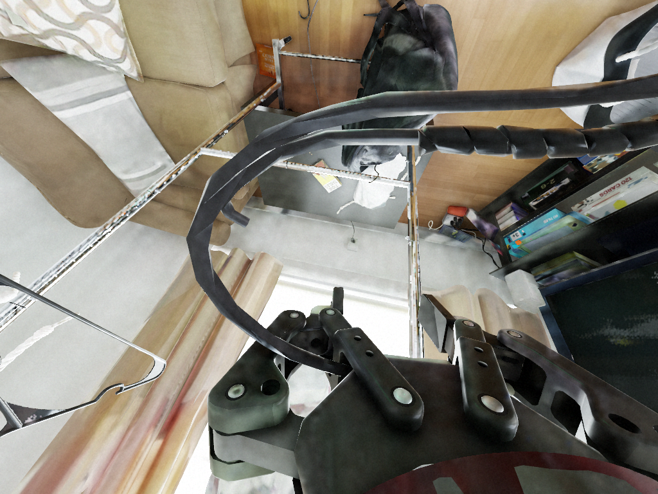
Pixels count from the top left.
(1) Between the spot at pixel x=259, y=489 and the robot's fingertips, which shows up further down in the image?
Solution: In the image, the spot at pixel x=259, y=489 appears further down.
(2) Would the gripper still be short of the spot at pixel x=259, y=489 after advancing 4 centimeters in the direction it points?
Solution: no
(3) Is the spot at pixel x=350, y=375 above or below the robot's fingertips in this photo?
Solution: The spot at pixel x=350, y=375 appears below the robot's fingertips in the photo.
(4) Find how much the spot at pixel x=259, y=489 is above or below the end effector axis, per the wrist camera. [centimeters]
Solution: Looks like 22.5 centimeters down.
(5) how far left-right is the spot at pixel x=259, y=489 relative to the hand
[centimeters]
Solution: It's 11.3 centimeters to the left.
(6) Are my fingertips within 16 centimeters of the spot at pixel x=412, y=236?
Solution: no
